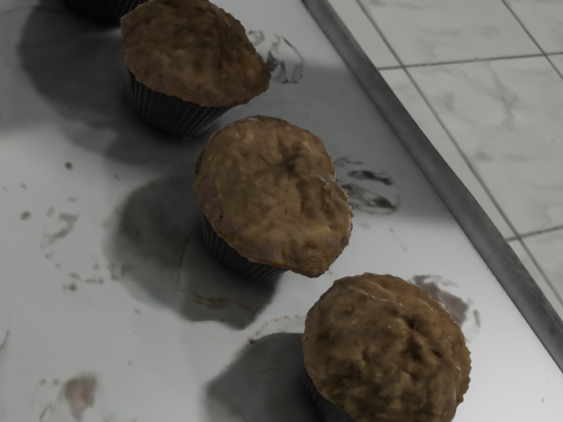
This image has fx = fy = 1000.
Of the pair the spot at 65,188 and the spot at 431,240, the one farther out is the spot at 431,240.
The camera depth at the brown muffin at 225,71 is 19.4 inches.
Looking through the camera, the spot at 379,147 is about 23.0 inches away.
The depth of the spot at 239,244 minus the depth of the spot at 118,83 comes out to -3.4 inches.
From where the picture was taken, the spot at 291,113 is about 22.5 inches away.
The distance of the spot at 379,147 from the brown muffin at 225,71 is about 5.1 inches.
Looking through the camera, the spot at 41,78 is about 20.2 inches away.
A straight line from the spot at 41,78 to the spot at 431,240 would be 8.9 inches long.
